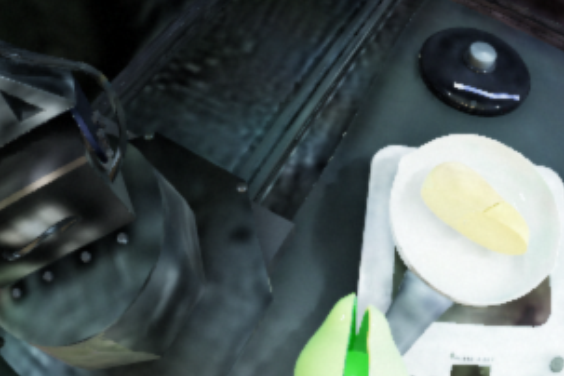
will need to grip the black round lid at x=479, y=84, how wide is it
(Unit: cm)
11.1cm

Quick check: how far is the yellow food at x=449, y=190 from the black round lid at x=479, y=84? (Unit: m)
0.166m

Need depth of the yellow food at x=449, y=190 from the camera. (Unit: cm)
26.6cm

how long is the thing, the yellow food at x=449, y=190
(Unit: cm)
7.7cm

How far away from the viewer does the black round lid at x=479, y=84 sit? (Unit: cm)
38.7cm

